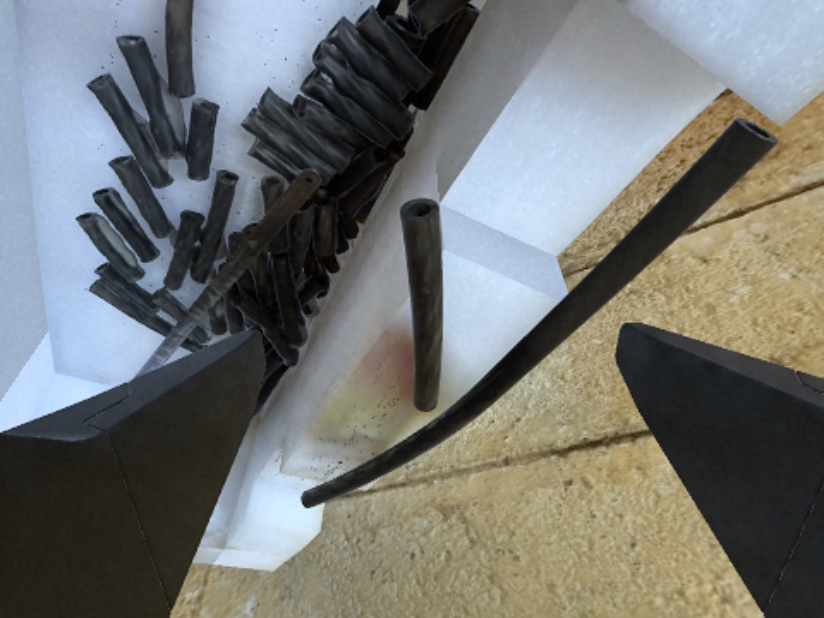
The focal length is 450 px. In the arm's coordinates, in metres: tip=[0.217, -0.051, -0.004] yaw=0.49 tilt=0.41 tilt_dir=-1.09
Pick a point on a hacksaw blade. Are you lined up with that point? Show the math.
Hacksaw blade: pixel (299, 196)
Where the gripper would land: (429, 249)
Gap right in the picture ≈ -0.065 m
Gap up in the picture ≈ -0.047 m, after correcting for the viewing angle (in raw pixels, the point is above the landing spot)
Picture right, in the arm's axes = (cos(yaw), sin(yaw)) = (cos(0.49), sin(0.49)) = (0.882, 0.471)
Picture up, in the arm's axes = (-sin(yaw), cos(yaw)) = (-0.471, 0.882)
Move = gap right × picture right + gap up × picture up = -0.065 × (0.882, 0.471) + (-0.047) × (-0.471, 0.882) = (-0.035, -0.072) m
Goal = tip + move = (0.217, -0.051) + (-0.035, -0.072) = (0.182, -0.123) m
Length of the move = √((-0.035)² + (-0.072)²) = 0.080 m
Lined up (within 0.02 m)? 0.080 ≥ 0.02, so no
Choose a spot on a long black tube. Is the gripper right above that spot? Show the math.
Long black tube: pixel (704, 194)
Where the gripper would land: (429, 249)
Gap right in the picture ≈ 0.074 m
Gap up in the picture ≈ 0.016 m
Picture right, in the arm's axes = (cos(yaw), sin(yaw)) = (cos(0.49), sin(0.49)) = (0.882, 0.471)
Picture up, in the arm's axes = (-sin(yaw), cos(yaw)) = (-0.471, 0.882)
Move = gap right × picture right + gap up × picture up = 0.074 × (0.882, 0.471) + 0.016 × (-0.471, 0.882) = (0.058, 0.049) m
Goal = tip + move = (0.217, -0.051) + (0.058, 0.049) = (0.275, -0.002) m
Length of the move = √(0.058² + 0.049²) = 0.076 m
Lined up (within 0.02 m)? 0.076 ≥ 0.02, so no
